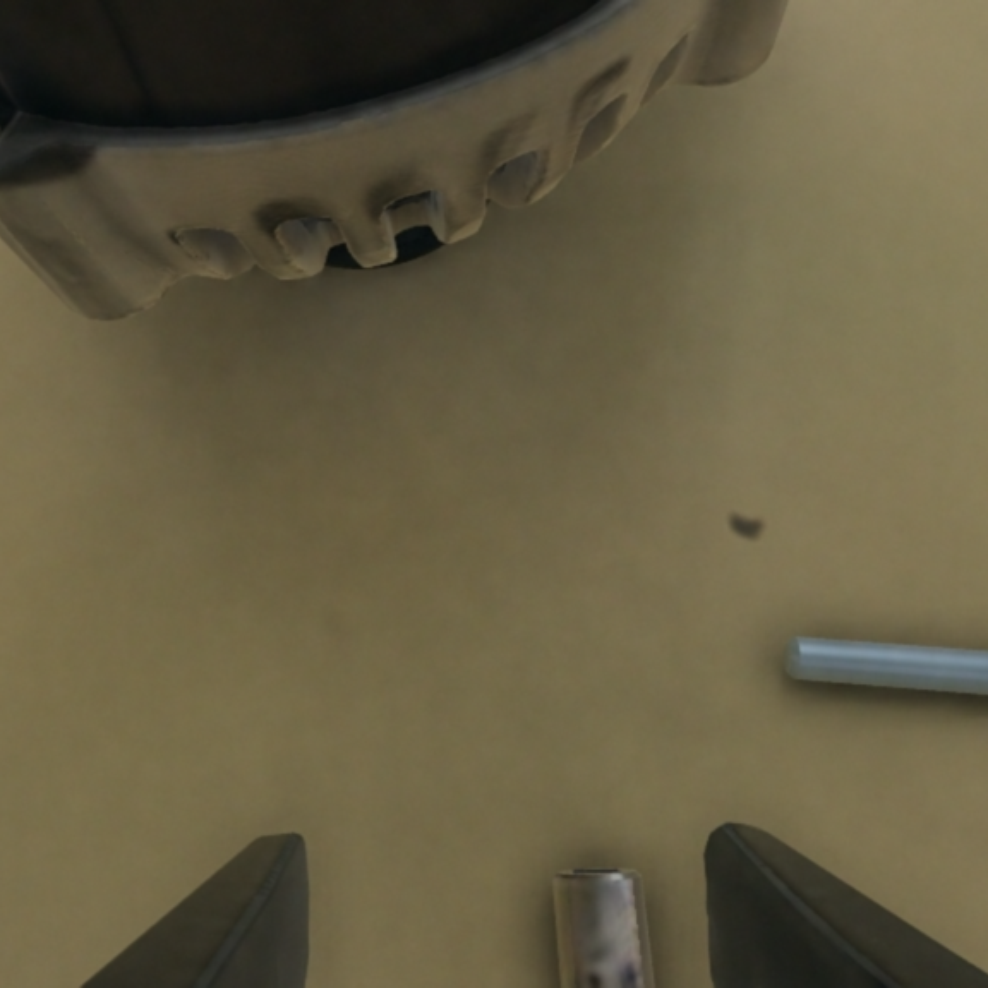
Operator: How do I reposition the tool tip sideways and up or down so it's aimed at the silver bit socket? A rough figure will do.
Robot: right 1 cm / down 2 cm
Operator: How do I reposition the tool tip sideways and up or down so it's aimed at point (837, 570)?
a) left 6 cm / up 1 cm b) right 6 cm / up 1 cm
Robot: b
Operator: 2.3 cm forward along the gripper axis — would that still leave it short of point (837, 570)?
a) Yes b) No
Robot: a
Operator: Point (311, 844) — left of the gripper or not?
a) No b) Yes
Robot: b
